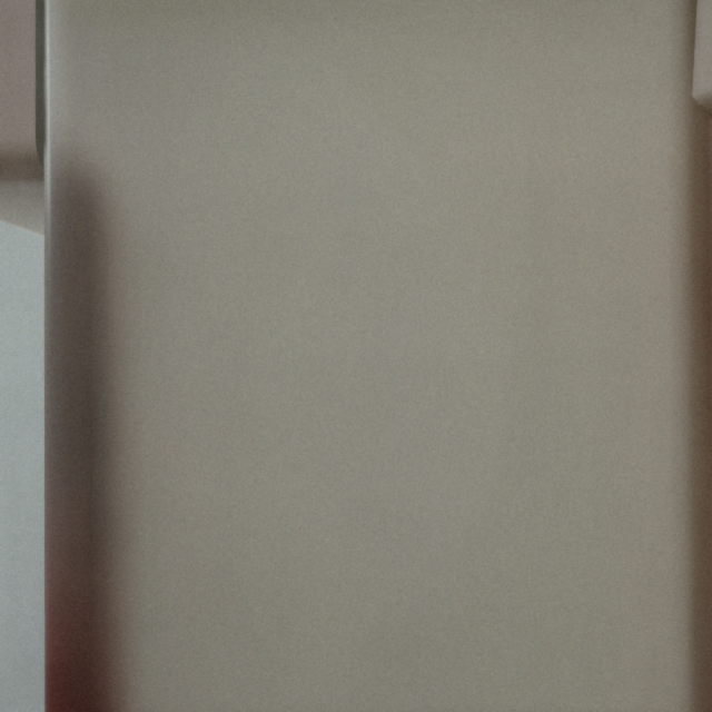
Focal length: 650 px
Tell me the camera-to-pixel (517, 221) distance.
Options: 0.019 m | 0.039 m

0.039 m

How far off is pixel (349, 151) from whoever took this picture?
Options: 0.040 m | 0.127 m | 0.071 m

0.040 m

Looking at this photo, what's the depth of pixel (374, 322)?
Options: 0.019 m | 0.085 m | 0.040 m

0.040 m

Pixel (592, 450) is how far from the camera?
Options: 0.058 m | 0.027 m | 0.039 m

0.039 m

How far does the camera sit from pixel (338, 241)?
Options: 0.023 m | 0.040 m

0.040 m

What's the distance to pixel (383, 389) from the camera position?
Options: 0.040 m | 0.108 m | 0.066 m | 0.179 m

0.040 m

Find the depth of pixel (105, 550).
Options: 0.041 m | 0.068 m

0.041 m

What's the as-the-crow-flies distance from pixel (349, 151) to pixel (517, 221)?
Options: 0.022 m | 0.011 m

0.011 m

